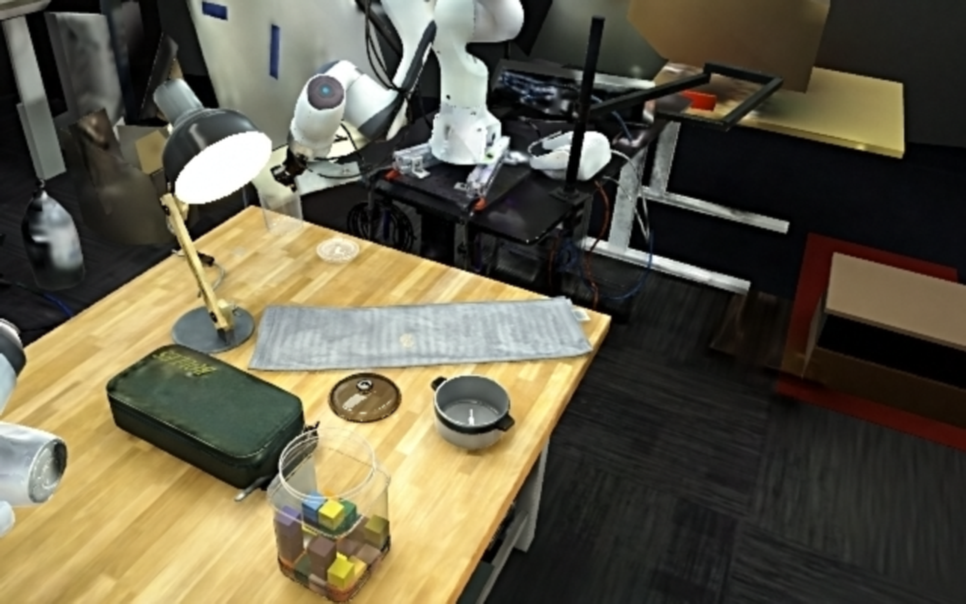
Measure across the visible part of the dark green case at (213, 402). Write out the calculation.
Actual size ~ 16.9 cm
Edge pixels: (178, 458), (236, 366)
Size in pixels = sqrt((236 - 178)**2 + (458 - 366)**2) = 109 px
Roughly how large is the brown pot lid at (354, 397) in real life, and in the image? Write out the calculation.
Actual size ~ 12.4 cm
Edge pixels: (327, 397), (401, 397)
Size in pixels = 401 - 327 = 74 px
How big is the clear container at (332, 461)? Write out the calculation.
Actual size ~ 22.2 cm
Edge pixels: (329, 427), (329, 599)
Size in pixels = 599 - 427 = 172 px
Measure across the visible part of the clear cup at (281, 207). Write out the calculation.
Actual size ~ 8.2 cm
Edge pixels: (262, 213), (300, 203)
Size in pixels = sqrt((300 - 262)**2 + (213 - 203)**2) = 39 px
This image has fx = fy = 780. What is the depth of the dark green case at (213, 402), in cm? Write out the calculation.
Distance from the camera = focal length * actual size / size in pixels = 780 * 16.9 / 109 = 120.9 cm
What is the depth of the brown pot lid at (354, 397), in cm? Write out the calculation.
Distance from the camera = focal length * actual size / size in pixels = 780 * 12.4 / 74 = 130.7 cm
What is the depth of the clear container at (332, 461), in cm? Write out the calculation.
Distance from the camera = focal length * actual size / size in pixels = 780 * 22.2 / 172 = 100.7 cm
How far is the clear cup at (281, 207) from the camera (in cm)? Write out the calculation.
Distance from the camera = focal length * actual size / size in pixels = 780 * 8.2 / 39 = 164.0 cm
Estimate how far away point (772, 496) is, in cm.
222.0
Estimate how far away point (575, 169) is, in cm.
190.8
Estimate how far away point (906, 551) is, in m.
2.089
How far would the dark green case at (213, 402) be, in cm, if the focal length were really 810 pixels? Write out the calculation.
Distance from the camera = focal length * actual size / size in pixels = 810 * 16.9 / 109 = 125.6 cm
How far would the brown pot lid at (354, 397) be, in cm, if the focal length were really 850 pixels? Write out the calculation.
Distance from the camera = focal length * actual size / size in pixels = 850 * 12.4 / 74 = 142.4 cm
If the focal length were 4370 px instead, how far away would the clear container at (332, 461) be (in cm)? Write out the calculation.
Distance from the camera = focal length * actual size / size in pixels = 4370 * 22.2 / 172 = 564.0 cm
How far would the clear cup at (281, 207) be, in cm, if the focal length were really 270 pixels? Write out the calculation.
Distance from the camera = focal length * actual size / size in pixels = 270 * 8.2 / 39 = 56.8 cm
